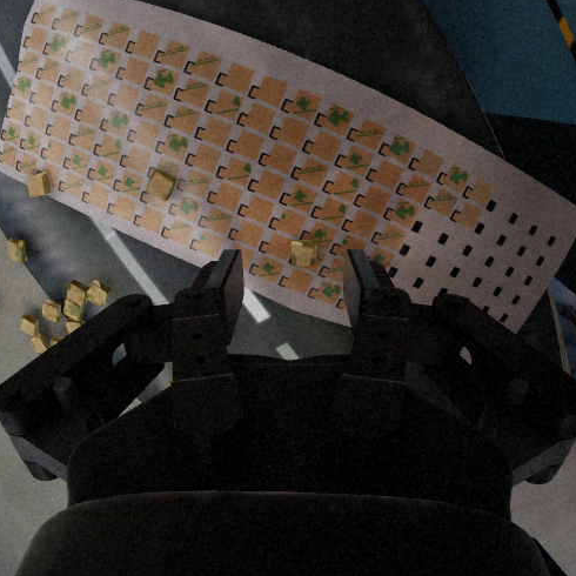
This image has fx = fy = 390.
(1) Give the depth of the point at (x=44, y=38) relative to the camera.
Solution: Approx. 128 mm.
(2) Judge whether the point at (x=216, y=451) lies more than 90 mm away from the camera. Return a boolean.
Solution: False
(3) what is distance of the point at (x=8, y=128) to the camera
Solution: Approx. 148 mm.
(4) Distance from the point at (x=216, y=451) to the point at (x=44, y=38)?
Solution: Approx. 184 mm.
(5) Depth check: is the point at (x=206, y=354) in front of the point at (x=27, y=159) from the camera's point of view? Return a boolean.
Solution: True
(6) Find the real distance, not the image one, between the point at (x=268, y=62) and the point at (x=8, y=128).
Solution: Approx. 134 mm.
(7) Find which of the point at (x=268, y=62) and the point at (x=87, y=367) lies farther from the camera.
Solution: The point at (x=268, y=62).
